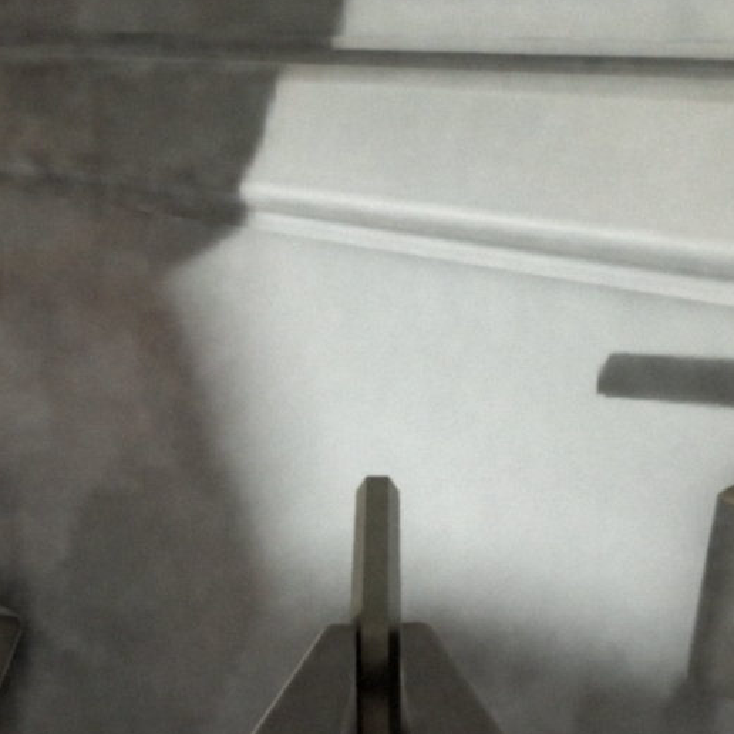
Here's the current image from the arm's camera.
[request] In this picture, how far from the camera is the spot at (438,724)? (Unit: m) A rough figure will do. Just the number.
[reply] 0.08
[request] Not the pixel distance, the real one: how far is the spot at (350,262) from the spot at (225,564)? (Unit: m) A rough figure will do. Just the number.
[reply] 0.06
[request] I'm trying to tell which is farther from the camera, the spot at (30,214) or the spot at (471,333).
[reply] spot at (30,214)
[request] Work out how far the spot at (687,387) is from the camera's viewpoint. (Unit: m) A rough figure will do. Just the number.
[reply] 0.13
[request] Length of the straight line joining the spot at (471,333) and the spot at (687,387)? (Unit: m) A rough figure will do. Just the number.
[reply] 0.03
[request] Work out which of the spot at (579,464) and the spot at (225,564) is closer to the camera.
[reply] spot at (579,464)
[request] What's the distance from my viewpoint to the spot at (350,262)? (Unit: m) A rough figure will do. Just the number.
[reply] 0.16
